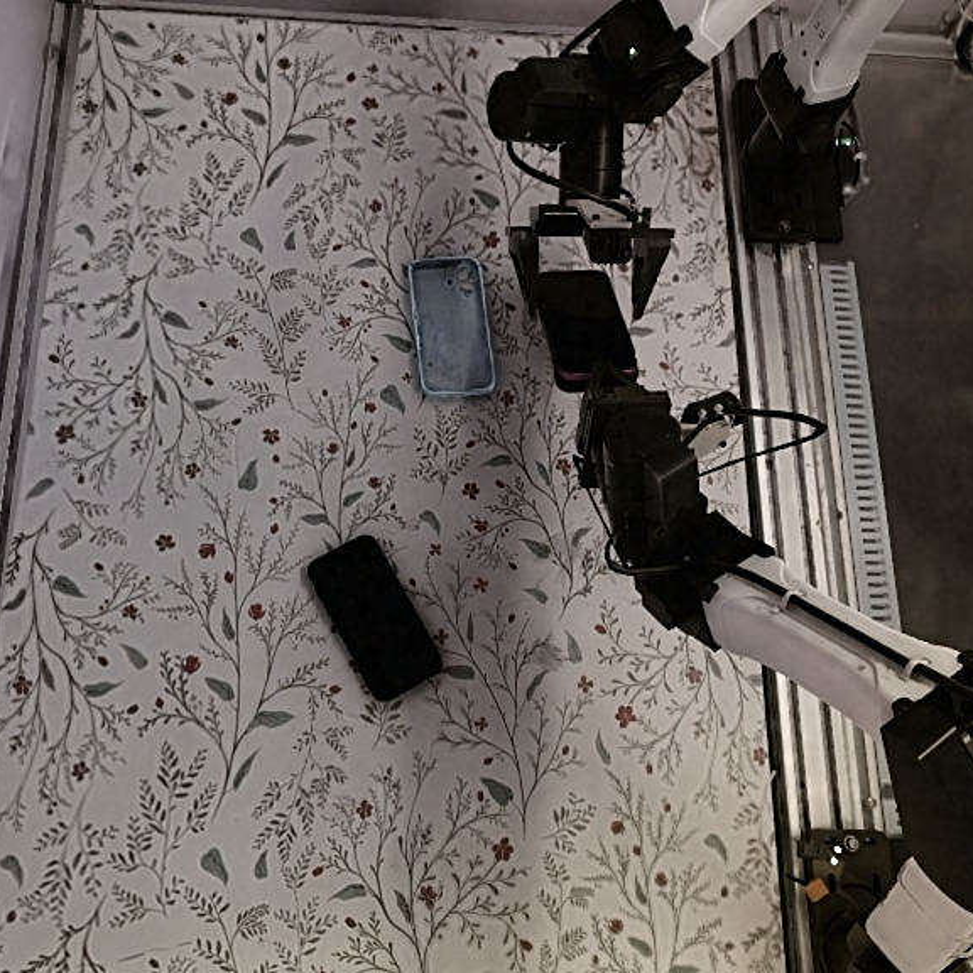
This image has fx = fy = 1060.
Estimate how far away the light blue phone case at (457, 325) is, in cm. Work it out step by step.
Real size: about 7.8 cm
Endpoints: (413, 331), (488, 322)
Size in the image = sqrt((488 - 413)^2 + (331 - 322)^2) = 76 px
Distance = focal length * real size / size in the image = 1060 * 7.8 / 76 = 108.8 cm
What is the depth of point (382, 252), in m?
1.10
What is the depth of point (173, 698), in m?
0.95
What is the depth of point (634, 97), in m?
0.88
